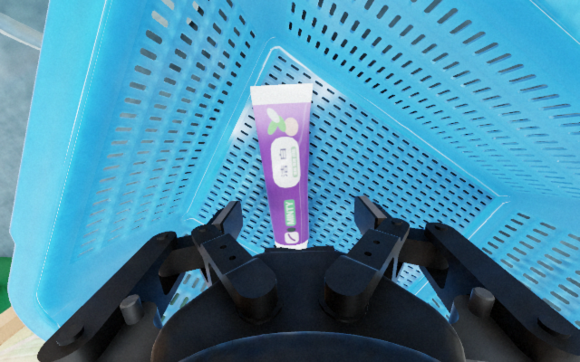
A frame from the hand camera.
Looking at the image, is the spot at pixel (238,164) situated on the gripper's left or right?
left
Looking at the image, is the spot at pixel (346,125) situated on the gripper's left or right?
right
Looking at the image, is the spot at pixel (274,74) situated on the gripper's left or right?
left
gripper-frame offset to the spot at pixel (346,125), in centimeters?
4 cm to the right, then 6 cm up, then 4 cm forward
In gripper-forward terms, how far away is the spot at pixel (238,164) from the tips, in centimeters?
approximately 4 cm
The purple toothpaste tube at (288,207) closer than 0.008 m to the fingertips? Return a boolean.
false
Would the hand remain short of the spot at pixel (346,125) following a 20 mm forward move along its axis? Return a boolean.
true
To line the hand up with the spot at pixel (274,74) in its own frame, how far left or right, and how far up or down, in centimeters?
2 cm to the left, then 10 cm up
